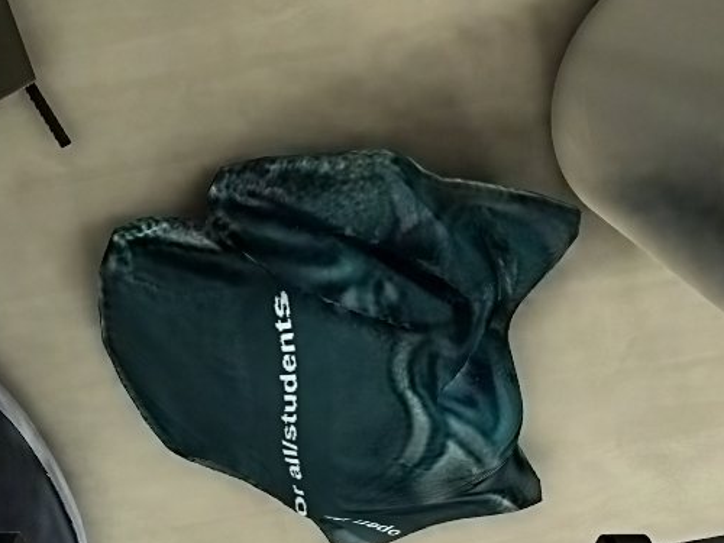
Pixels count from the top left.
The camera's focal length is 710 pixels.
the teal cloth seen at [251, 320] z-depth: 23.0cm.
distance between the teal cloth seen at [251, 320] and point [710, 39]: 15.1cm.
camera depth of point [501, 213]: 24.7cm.
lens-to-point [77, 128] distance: 24.8cm.
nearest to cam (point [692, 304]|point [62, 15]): Point [62, 15].
